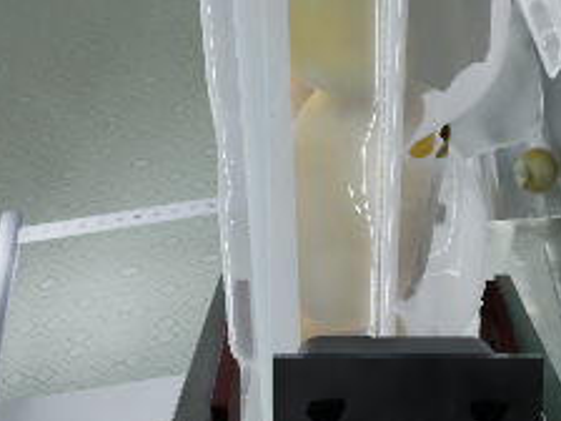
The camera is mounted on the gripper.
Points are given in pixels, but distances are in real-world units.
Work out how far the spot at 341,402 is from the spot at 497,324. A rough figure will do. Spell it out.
nine centimetres
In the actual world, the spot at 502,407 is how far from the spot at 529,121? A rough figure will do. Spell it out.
eighty-five centimetres
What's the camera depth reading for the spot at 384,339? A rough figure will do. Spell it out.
nine centimetres
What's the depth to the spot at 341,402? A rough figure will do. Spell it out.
eight centimetres
